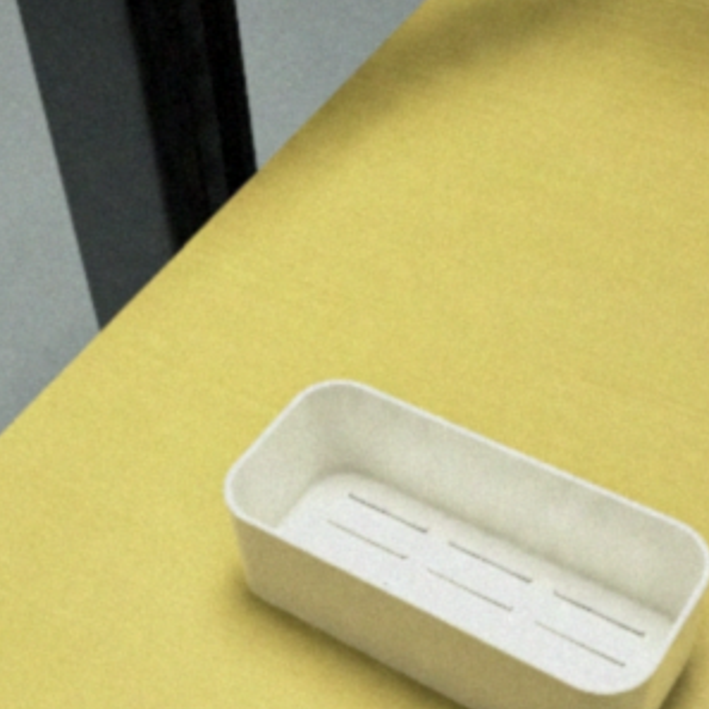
[INFO] more distant: point x=583, y=242 or the white oblong tray located at x=390, y=485: point x=583, y=242
[INFO] further back: point x=700, y=108 or point x=211, y=602: point x=700, y=108
[INFO] depth reading for point x=323, y=127: 71.6 cm
[INFO] estimated depth of point x=182, y=464: 56.6 cm
[INFO] point x=531, y=294 observed depth: 62.3 cm
[INFO] point x=693, y=153 depth estimate: 68.4 cm
